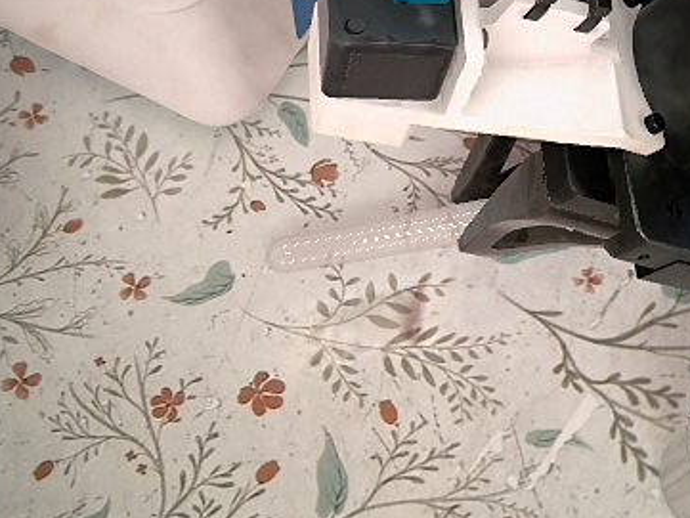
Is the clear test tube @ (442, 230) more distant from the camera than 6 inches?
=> yes
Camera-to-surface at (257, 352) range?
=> I'd estimate 15.0 inches.
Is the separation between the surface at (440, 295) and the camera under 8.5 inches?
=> no
